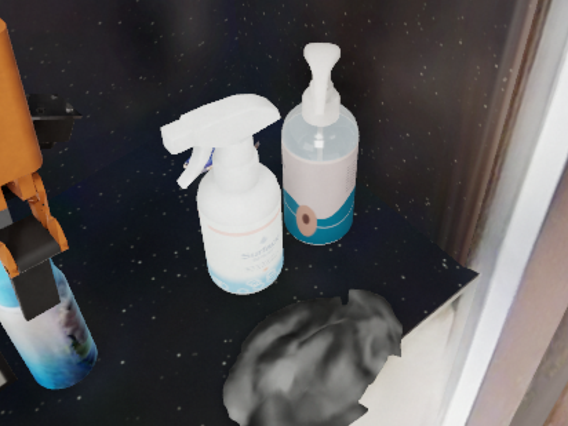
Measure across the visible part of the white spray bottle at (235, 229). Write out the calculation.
Physical size ≈ 6.1 cm
Endpoints: (202, 232), (280, 226)
Apparent size = sqrt((280 - 202)^2 + (232 - 226)^2) = 78 px
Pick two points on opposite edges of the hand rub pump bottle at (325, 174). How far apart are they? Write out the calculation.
Physical size ≈ 6.3 cm
Endpoints: (282, 174), (355, 174)
Apparent size = 355 - 282 = 73 px
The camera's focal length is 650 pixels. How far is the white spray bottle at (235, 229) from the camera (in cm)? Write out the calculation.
Depth = focal length * physical size / apparent size = 650 * 6.1 / 78 = 50.8 cm
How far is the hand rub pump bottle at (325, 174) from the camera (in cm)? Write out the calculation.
Depth = focal length * physical size / apparent size = 650 * 6.3 / 73 = 56.1 cm
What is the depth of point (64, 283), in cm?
43.0
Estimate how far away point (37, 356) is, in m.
0.439
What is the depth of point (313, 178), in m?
0.541
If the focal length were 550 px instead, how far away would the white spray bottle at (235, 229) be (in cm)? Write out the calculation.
Depth = focal length * physical size / apparent size = 550 * 6.1 / 78 = 43.0 cm
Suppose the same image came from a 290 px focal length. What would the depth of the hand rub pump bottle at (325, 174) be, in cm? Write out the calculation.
Depth = focal length * physical size / apparent size = 290 * 6.3 / 73 = 25.0 cm
